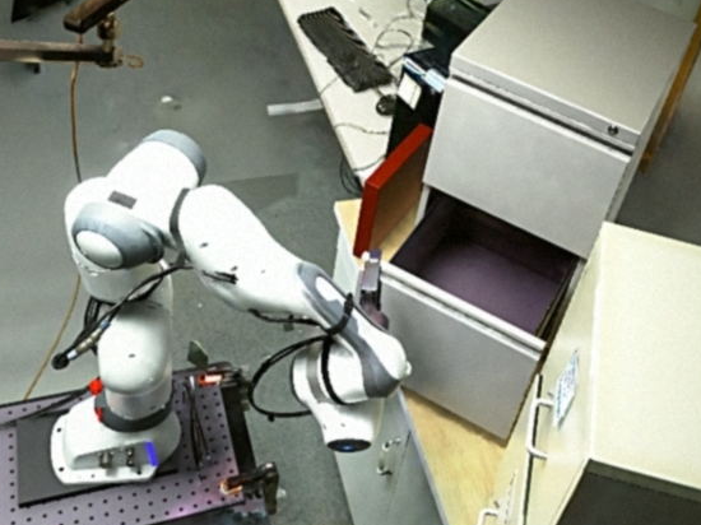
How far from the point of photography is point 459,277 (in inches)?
83.09

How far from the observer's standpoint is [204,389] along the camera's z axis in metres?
1.90

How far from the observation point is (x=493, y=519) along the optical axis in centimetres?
158.8

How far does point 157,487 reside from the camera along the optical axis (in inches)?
69.05

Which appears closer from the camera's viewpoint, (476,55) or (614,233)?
(614,233)

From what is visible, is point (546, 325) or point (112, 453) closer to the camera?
point (112, 453)

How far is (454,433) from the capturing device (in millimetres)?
1906

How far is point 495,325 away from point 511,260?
1.727ft

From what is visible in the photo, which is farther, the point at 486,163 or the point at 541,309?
the point at 541,309

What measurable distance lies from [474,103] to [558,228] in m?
0.31

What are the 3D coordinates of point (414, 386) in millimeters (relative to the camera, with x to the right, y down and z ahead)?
(136, 248, 1898)

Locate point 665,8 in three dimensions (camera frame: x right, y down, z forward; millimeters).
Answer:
(870, -696, 2351)

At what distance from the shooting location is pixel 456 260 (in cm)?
214.5

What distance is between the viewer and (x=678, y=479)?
98.5 centimetres

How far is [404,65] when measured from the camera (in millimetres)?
2338

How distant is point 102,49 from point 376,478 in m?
1.24

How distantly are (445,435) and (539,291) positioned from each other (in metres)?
0.43
